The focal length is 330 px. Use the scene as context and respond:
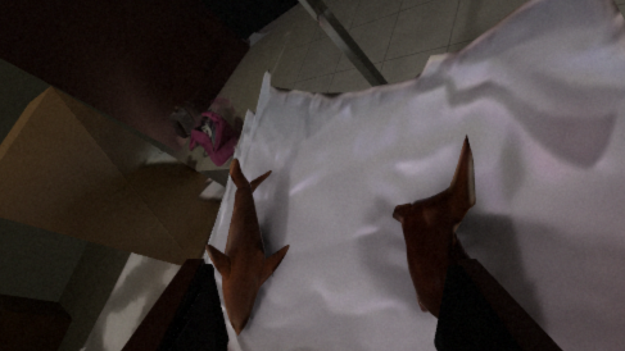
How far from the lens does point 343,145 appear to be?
409 mm

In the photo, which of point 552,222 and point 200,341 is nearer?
point 200,341

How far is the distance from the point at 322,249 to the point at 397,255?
8.5 centimetres

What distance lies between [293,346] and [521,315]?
0.329m

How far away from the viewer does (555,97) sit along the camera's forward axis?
0.306 metres

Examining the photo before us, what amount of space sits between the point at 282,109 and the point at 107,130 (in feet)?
0.754

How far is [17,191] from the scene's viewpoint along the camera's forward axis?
36.6 cm

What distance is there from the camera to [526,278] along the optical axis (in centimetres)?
26.0

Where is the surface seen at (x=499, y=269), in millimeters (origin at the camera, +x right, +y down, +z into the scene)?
(154, 78, 273)

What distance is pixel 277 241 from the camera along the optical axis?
406 mm

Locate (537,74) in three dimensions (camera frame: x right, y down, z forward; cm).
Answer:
(21.8, -9.8, 32.4)

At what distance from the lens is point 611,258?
0.237 m

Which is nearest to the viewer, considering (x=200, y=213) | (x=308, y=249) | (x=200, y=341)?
(x=200, y=341)

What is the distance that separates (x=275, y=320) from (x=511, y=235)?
0.820 ft

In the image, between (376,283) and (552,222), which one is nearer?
(552,222)

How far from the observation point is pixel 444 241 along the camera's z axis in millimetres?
253

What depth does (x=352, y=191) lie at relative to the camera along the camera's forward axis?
0.378m
